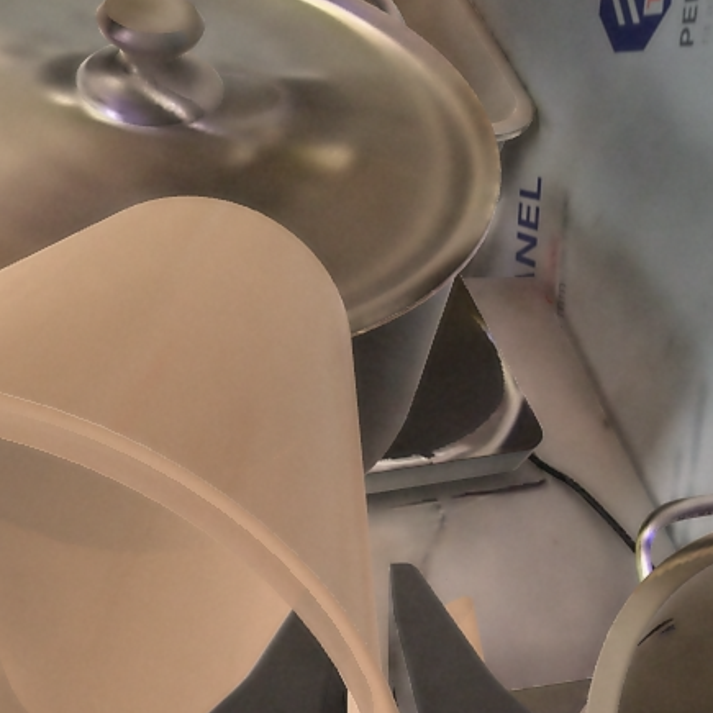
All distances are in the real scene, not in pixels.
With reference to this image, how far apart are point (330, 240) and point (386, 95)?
3.98 inches

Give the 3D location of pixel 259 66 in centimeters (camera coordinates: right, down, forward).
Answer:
(-4.0, -11.9, 37.8)

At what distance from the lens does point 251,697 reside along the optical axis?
2.90 inches

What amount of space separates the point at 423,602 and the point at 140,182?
0.25 m

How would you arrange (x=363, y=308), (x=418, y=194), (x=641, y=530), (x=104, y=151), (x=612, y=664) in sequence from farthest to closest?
1. (x=641, y=530)
2. (x=612, y=664)
3. (x=418, y=194)
4. (x=104, y=151)
5. (x=363, y=308)

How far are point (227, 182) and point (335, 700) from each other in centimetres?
26.0

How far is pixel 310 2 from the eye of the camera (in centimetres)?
43.4

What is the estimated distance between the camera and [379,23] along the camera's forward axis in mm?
434

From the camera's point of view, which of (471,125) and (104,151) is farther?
(471,125)

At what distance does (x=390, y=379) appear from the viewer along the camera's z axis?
1.153 ft

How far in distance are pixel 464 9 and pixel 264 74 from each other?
0.91 meters

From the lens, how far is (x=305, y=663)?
0.08 metres

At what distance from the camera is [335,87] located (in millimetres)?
380

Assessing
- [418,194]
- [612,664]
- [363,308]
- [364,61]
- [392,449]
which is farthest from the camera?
[392,449]

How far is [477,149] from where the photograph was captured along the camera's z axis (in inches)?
14.69

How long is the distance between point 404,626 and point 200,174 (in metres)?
0.26

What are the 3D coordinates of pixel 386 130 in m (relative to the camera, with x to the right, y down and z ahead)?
(0.012, -0.090, 0.366)

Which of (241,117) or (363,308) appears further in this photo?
(241,117)

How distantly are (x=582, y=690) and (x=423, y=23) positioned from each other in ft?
3.22

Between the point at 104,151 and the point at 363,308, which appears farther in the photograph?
the point at 104,151

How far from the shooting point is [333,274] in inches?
11.95

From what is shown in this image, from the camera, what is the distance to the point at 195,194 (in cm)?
31.5

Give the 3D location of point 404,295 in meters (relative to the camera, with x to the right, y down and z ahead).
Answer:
(0.016, -0.020, 0.302)
